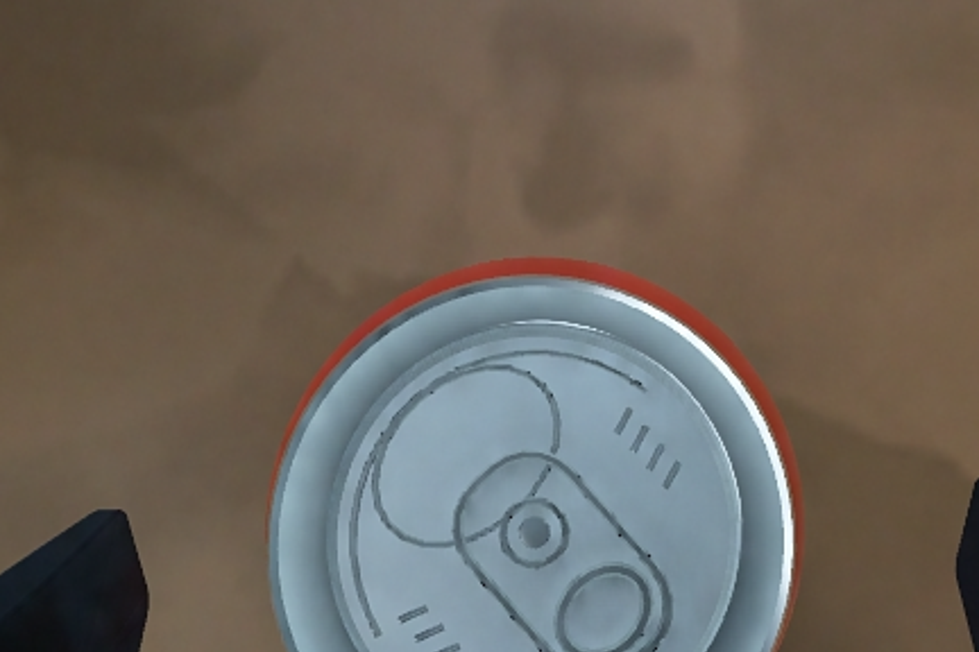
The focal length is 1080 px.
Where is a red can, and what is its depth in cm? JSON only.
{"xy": [560, 424], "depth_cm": 11.8}
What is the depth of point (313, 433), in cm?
11.4
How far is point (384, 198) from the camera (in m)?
0.240
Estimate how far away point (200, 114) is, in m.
0.242
